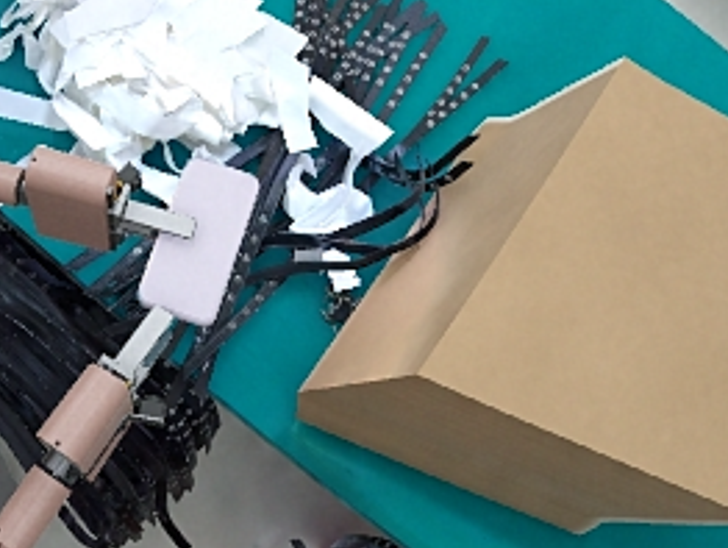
[request] In three-dimensional space, how far apart are the spot at x=701, y=118 and the cardboard box at pixel x=665, y=388? Tell me briefly.
[reply] About 377 millimeters apart.
[request] What's the distance from my viewpoint to the cardboard box at pixel x=665, y=388? Tell me briefly.
[reply] I'd say 868 millimeters.
[request] The spot at x=154, y=79 further away than the spot at x=62, y=215? Reply YES or NO.
[reply] YES
[request] What's the camera depth reading for the phone at pixel x=215, y=196? Tell me briefly.
[reply] Depth: 866 millimeters.
[request] Which object, the spot at x=187, y=143 or the spot at x=701, y=118, has more distance to the camera? Tell me briefly.
[reply] The spot at x=187, y=143, by depth.
[request] How distant is the spot at x=195, y=360 from the phone at pixel x=215, y=196? Tell me briefly.
[reply] Approximately 326 millimeters.
[request] The spot at x=482, y=193 is how far from the camera? Tell me briefly.
[reply] The spot at x=482, y=193 sits about 1073 millimeters away.
